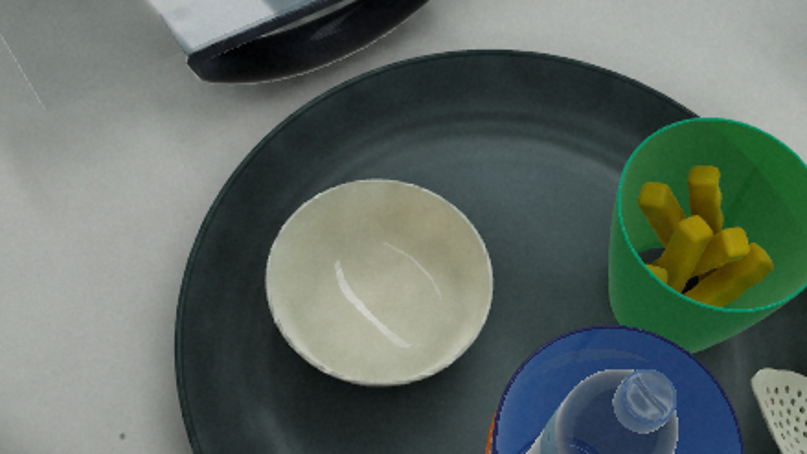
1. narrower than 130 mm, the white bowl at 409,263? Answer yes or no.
Yes
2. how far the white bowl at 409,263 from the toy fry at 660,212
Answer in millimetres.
101 mm
